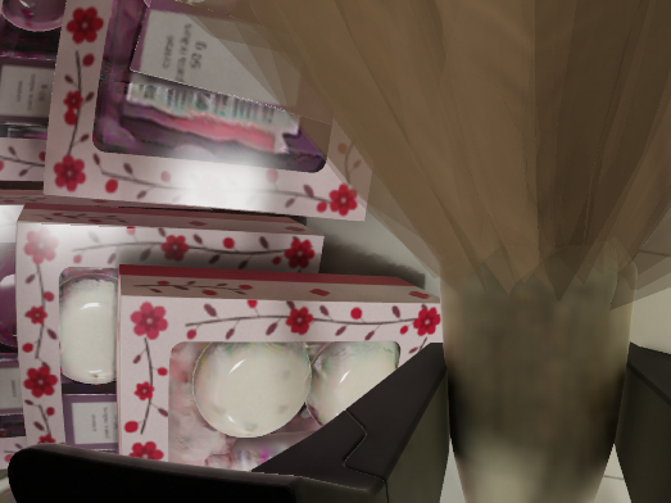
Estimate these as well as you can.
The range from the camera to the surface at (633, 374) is 0.083 m.
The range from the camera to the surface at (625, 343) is 0.082 m.
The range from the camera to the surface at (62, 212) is 0.283 m.
